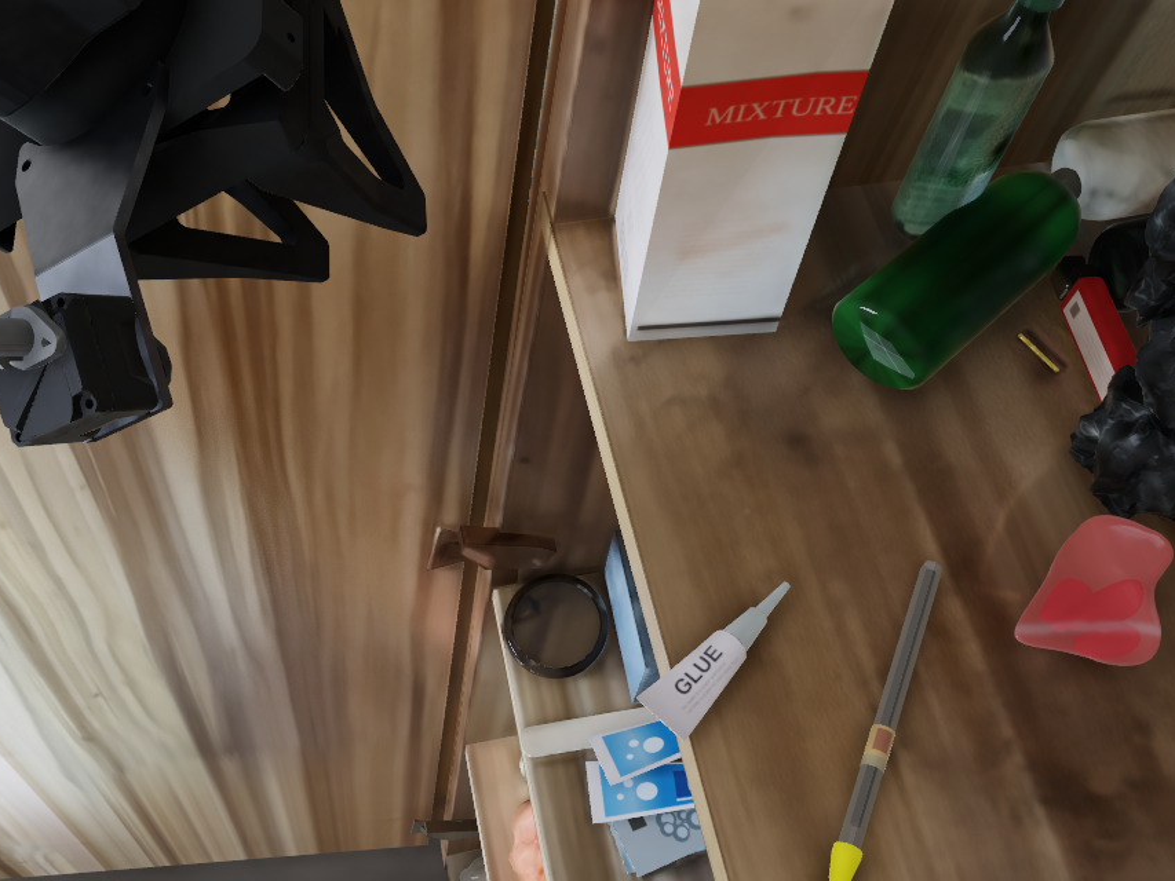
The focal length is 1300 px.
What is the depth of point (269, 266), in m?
0.367
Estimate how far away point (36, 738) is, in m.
1.092
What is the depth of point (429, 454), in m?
0.723
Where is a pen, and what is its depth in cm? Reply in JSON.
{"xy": [918, 609], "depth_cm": 46.3}
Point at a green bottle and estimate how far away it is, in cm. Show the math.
Location: (940, 163)
Edges: (941, 97), (1014, 134)
Span in the image = sqrt((1014 - 941)^2 + (134 - 97)^2) = 82 px
Physical span ≈ 3.1 cm
Distance = focal length * physical span / span in the image = 1300 * 3.1 / 82 = 49.1 cm
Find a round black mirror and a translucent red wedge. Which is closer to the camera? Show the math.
Round black mirror: pixel (562, 621), depth ≈ 87.7 cm
Translucent red wedge: pixel (1109, 593), depth ≈ 46.5 cm
Comparison: 46.5 < 87.7
Answer: translucent red wedge
